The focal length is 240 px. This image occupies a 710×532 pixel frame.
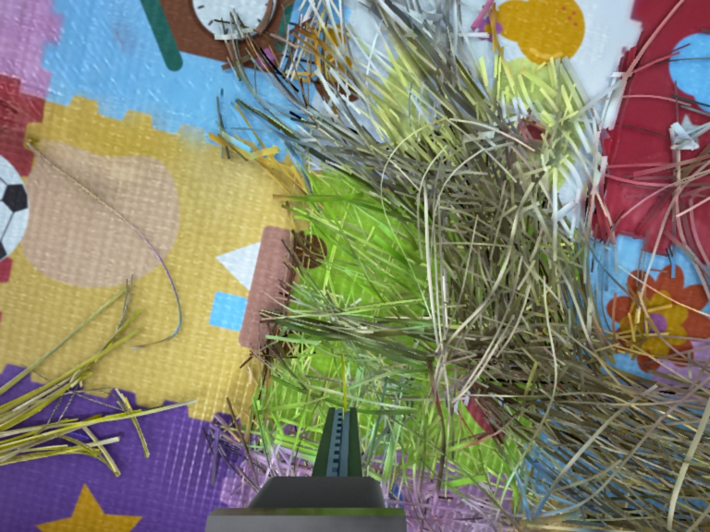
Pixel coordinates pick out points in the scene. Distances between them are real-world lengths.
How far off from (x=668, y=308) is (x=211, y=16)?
1.935 feet

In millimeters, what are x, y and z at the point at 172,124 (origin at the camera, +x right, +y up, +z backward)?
(-196, 153, -256)

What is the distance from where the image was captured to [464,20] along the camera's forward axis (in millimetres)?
255

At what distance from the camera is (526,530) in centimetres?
25.3

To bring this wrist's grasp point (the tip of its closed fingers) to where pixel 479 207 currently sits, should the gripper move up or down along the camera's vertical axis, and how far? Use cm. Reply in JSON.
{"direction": "up", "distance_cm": 14.5}

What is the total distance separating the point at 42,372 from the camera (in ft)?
0.86

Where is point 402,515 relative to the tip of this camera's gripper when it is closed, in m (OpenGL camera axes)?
(0.013, 0.053, 0.093)

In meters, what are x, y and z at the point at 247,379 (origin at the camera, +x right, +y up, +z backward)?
(-0.119, -0.125, -0.263)

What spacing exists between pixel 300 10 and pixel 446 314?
0.35 metres

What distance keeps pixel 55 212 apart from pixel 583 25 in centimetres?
60.3

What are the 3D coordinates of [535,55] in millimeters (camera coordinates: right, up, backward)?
(194, 226, -256)

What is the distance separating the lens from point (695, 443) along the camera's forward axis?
0.22 meters

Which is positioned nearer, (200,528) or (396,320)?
(396,320)

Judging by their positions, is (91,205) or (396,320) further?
(91,205)

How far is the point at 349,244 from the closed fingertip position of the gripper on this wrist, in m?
0.16

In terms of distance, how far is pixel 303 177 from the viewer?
0.792 feet

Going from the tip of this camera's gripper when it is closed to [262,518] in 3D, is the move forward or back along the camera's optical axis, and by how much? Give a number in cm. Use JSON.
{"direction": "back", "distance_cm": 9.3}

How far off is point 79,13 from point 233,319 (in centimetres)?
36.3

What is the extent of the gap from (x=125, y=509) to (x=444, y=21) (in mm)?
631

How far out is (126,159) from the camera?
0.26 m

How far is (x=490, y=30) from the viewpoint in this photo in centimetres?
25.5

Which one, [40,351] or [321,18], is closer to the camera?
[321,18]

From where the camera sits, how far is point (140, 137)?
25.6 centimetres

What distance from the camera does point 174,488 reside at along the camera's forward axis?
26.6cm

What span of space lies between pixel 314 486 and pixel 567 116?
13.76 inches
